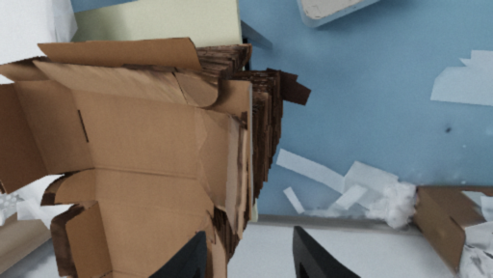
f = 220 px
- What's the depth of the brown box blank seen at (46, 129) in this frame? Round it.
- 9 inches.
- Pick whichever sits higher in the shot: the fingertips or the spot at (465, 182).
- In the shot, the spot at (465, 182) appears higher than the fingertips.
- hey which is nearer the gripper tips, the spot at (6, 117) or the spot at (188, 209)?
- The spot at (188, 209).
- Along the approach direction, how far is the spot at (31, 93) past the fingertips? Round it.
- 5 inches.
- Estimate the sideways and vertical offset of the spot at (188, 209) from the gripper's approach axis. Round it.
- The in-plane displacement from the gripper axis to the spot at (188, 209) amounts to 3 inches left and 3 inches down.
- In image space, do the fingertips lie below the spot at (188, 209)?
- Yes.
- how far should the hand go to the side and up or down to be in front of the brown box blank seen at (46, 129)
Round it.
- Left: 8 inches, then up: 1 inch.
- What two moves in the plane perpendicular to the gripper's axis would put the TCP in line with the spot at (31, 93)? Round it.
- Move the gripper 8 inches left and 2 inches up.
